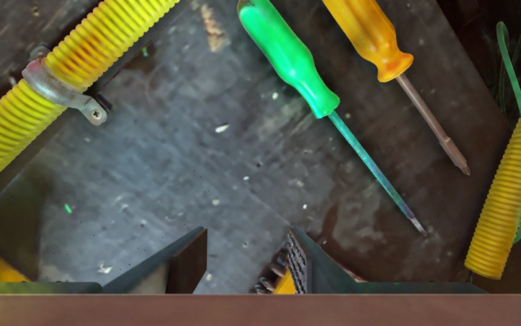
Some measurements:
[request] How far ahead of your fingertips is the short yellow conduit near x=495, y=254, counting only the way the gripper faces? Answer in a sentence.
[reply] The forward distance from the fingertips along the gripper's pointing direction to the short yellow conduit near x=495, y=254 is 58 mm.
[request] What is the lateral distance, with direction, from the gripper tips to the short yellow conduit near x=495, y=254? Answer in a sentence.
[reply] Measured left/right from the fingertips, the short yellow conduit near x=495, y=254 sits 210 mm to the right.
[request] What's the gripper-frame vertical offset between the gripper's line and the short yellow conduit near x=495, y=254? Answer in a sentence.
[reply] In the gripper frame, the short yellow conduit near x=495, y=254's up/down displacement from the approach line is 23 mm down.
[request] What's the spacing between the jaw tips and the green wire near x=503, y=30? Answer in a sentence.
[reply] From the end effector fingertips to the green wire near x=503, y=30 it is 289 mm.
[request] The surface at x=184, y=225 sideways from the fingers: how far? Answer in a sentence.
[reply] Compared with the fingertips, the surface at x=184, y=225 sits off to the side by 53 mm to the left.
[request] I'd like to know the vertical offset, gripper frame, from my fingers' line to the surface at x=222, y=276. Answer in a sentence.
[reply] Measured in the wrist cam image, the surface at x=222, y=276's vertical distance from the end effector's aim line is 41 mm down.
